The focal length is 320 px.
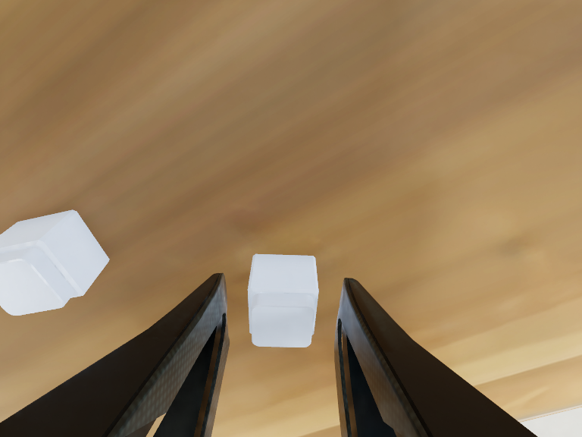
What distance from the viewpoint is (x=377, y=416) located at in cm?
8.0

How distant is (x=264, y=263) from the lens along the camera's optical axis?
0.098 metres

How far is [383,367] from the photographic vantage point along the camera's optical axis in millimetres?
56

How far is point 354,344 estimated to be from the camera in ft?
0.249

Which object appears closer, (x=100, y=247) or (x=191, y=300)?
(x=191, y=300)

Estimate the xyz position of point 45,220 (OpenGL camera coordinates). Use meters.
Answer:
(-0.070, -0.001, -0.091)

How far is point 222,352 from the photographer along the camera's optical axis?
0.090 metres

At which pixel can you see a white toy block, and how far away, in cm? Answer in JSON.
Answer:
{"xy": [292, 299], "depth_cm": 8.8}

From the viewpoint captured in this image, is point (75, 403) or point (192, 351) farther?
point (192, 351)

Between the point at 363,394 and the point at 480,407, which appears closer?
the point at 480,407

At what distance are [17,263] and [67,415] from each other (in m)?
0.052

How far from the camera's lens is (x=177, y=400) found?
0.081 meters

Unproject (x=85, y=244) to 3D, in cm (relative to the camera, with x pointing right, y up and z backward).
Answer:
(-6.1, -0.8, -9.4)

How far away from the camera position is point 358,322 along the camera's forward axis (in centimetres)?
7.3

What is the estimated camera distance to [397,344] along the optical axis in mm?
64

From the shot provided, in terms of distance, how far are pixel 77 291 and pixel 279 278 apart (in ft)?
0.184

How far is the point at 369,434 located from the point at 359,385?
0.42 inches
